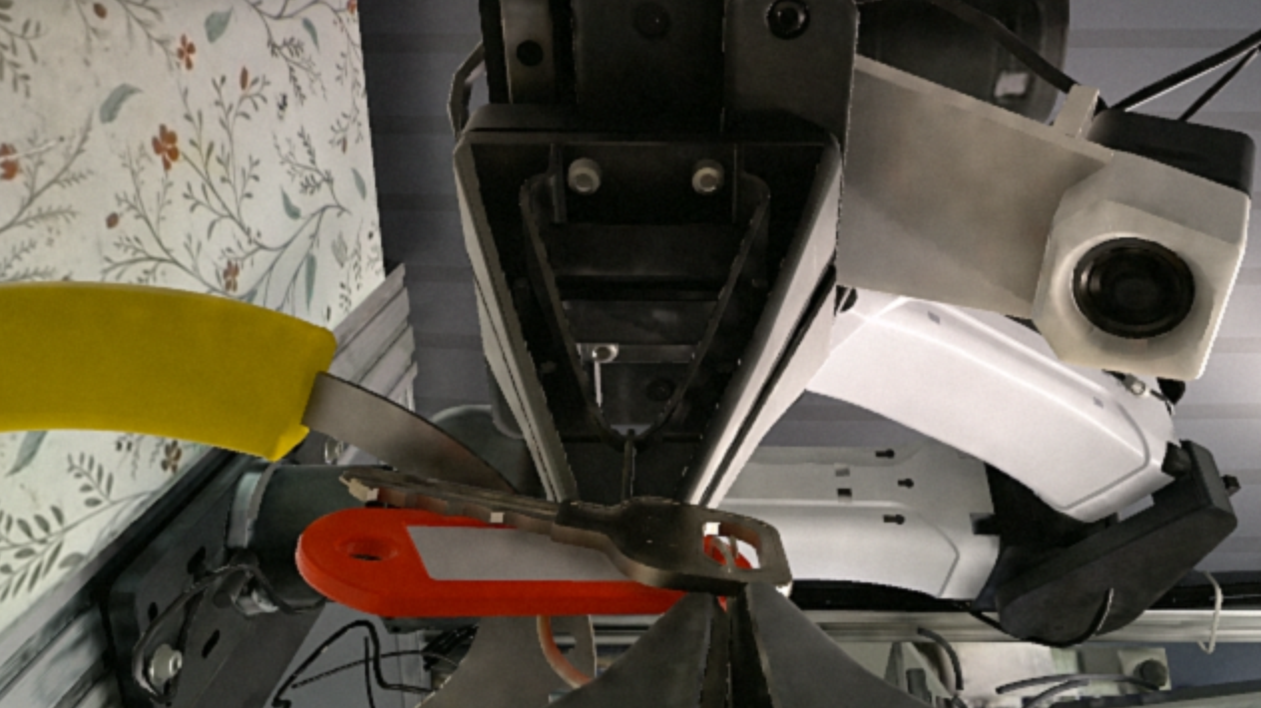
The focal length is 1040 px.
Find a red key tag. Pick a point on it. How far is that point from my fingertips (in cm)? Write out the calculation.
Where the fingertips would meet: at (730, 649), depth: about 10.8 cm
Red key tag: at (453, 553), depth: about 10.7 cm
Forward = object depth - fingertip depth = 10.7 - 10.8 = -0.1 cm
Right of the fingertips: about -2.8 cm
Down from the fingertips: about -1.0 cm
Distance = sqrt(forward^2 + right^2 + down^2) = sqrt((-0.1)^2 + (-2.8)^2 + (-1.0)^2) = 3.0 cm
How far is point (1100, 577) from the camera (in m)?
0.430
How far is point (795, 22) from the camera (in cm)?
17.1
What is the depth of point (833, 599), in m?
0.813
